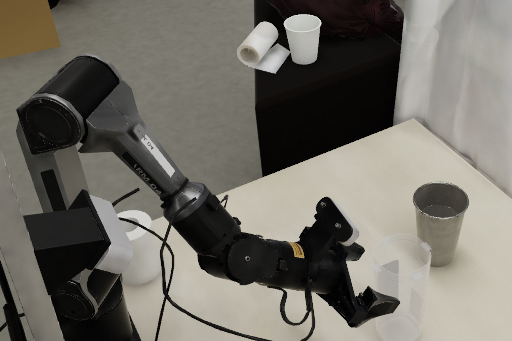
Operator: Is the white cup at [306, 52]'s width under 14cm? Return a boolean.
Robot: True
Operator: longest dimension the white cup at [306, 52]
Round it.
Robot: About 10cm.
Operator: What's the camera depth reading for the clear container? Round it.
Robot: About 105cm.
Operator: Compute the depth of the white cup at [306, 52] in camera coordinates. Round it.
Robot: About 148cm.
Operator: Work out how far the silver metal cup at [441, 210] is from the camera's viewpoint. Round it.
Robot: About 120cm.
